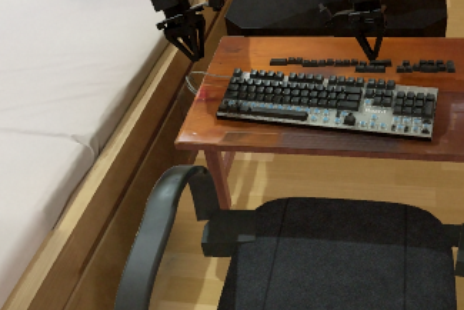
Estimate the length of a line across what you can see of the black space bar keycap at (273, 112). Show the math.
True size: about 11.9 cm
Edges: (251, 110), (308, 116)
Size in the image = sqrt((308 - 251)^2 + (116 - 110)^2) = 57 px
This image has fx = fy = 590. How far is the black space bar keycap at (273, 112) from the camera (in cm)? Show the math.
Distance = focal length * true size / size in the image = 590 * 11.9 / 57 = 123.2 cm
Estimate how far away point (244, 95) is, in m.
1.23
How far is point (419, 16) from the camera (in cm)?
154.5
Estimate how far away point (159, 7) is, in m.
1.16
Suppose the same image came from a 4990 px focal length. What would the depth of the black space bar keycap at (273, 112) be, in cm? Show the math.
Distance = focal length * true size / size in the image = 4990 * 11.9 / 57 = 1041.8 cm
